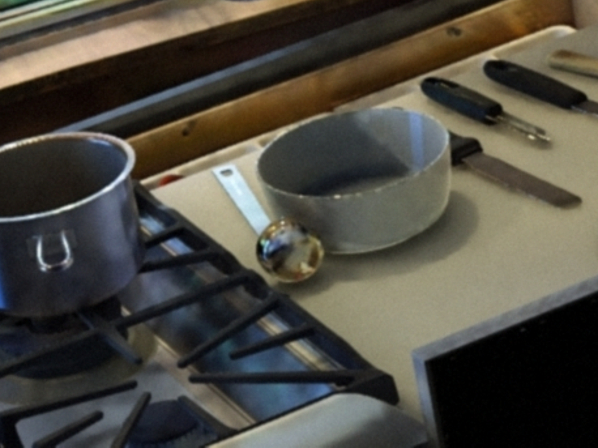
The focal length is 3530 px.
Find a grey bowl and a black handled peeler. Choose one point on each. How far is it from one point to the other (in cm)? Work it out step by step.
Grey bowl: at (405, 170), depth ≈ 323.2 cm
Black handled peeler: at (452, 90), depth ≈ 334.6 cm
Gap in the image plane ≈ 8.5 cm
Depth gap = 334.6 − 323.2 = 11.4 cm
Distance = √(gap in the image plane² + depth gap²) = √(8.5² + 11.4²) = 14.2 cm
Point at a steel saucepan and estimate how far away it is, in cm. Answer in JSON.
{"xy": [42, 222], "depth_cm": 296.4}
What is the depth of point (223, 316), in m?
3.041
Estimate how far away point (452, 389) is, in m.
2.725
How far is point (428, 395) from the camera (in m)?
2.725
